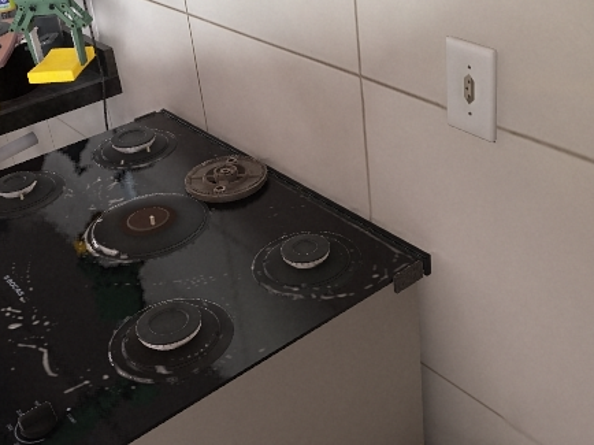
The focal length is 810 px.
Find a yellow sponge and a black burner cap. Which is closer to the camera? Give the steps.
Yellow sponge: pixel (58, 63), depth: about 144.2 cm
Black burner cap: pixel (170, 316), depth: about 104.3 cm
Compare the depths: 104.3 < 144.2
Closer to the camera: black burner cap
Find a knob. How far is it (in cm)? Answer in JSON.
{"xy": [36, 426], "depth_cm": 91.2}
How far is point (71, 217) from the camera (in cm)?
133.3
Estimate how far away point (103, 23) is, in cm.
179.1
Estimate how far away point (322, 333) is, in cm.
107.6
